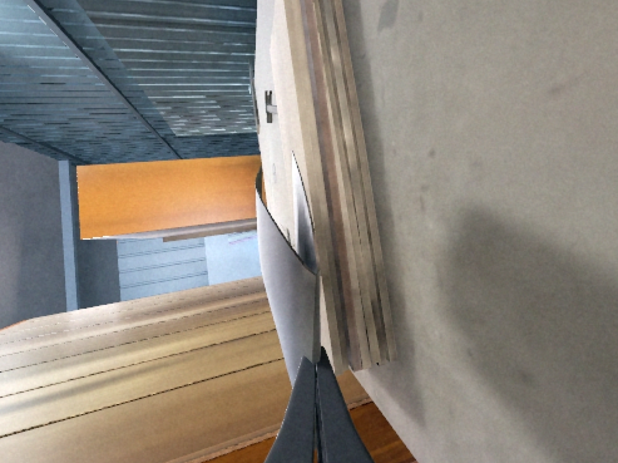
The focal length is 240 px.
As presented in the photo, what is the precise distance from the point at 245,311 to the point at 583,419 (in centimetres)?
84.3

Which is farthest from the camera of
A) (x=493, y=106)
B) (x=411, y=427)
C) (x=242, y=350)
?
(x=242, y=350)

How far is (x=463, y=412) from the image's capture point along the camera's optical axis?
0.207 metres

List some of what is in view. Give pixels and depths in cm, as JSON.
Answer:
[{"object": "light wooden plank", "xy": [374, 239], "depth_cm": 27.9}]

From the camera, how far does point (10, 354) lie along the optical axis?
0.794 metres

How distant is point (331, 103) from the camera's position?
283 millimetres

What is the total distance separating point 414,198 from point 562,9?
0.445 feet

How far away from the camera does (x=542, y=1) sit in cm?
10.1

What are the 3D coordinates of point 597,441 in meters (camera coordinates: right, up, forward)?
(0.134, -0.095, 0.125)

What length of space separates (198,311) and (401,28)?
1.024 meters

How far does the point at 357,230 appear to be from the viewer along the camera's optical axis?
0.935 feet

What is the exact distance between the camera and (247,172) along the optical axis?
1729 millimetres

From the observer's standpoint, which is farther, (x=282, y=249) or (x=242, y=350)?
(x=242, y=350)

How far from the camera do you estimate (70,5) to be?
101.2cm

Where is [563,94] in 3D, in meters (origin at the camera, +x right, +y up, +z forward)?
(0.116, 0.064, 0.103)

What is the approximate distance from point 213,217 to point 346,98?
5.158 ft

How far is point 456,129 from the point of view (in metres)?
0.157

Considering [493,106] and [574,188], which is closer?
[574,188]
